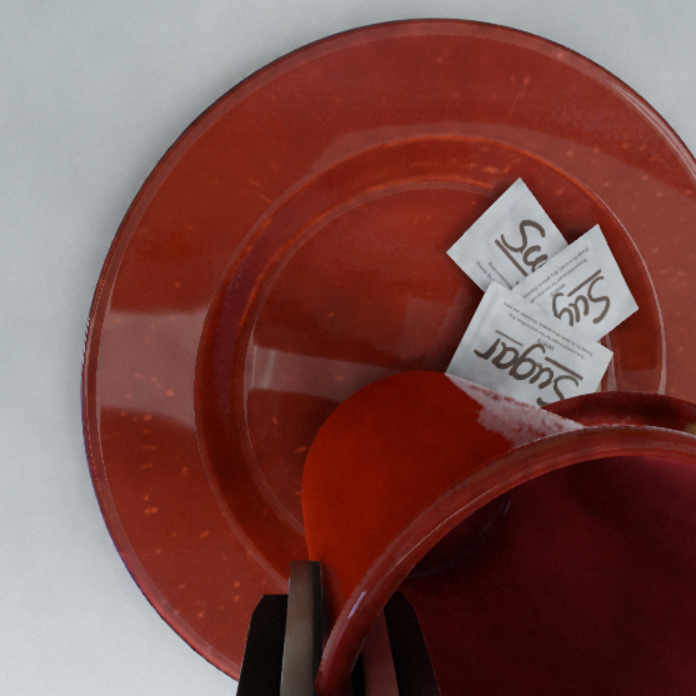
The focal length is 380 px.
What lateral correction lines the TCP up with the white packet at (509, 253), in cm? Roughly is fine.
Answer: Right: 7 cm.
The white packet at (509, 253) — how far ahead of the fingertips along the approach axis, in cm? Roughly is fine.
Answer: 7 cm.
